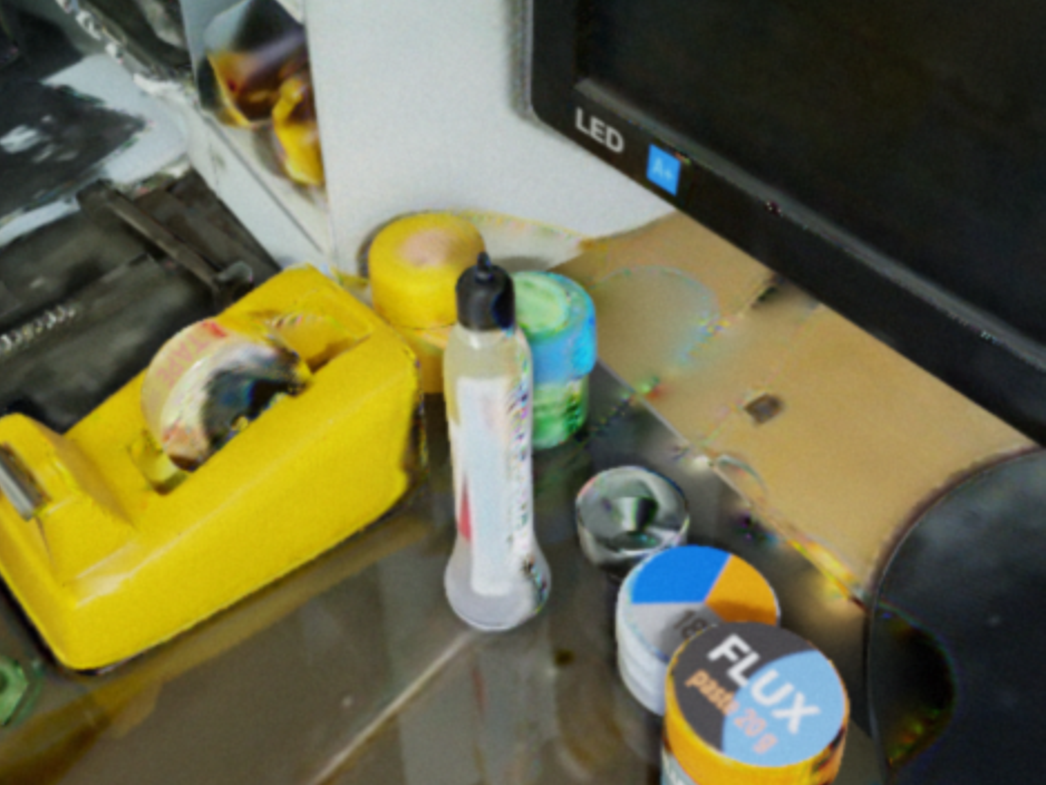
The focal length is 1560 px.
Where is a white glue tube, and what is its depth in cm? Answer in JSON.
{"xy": [480, 433], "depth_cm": 31.9}
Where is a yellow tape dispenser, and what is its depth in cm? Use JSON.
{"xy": [270, 505], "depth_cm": 36.7}
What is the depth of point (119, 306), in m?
0.440
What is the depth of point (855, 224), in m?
0.309
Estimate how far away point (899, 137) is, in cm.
29.0
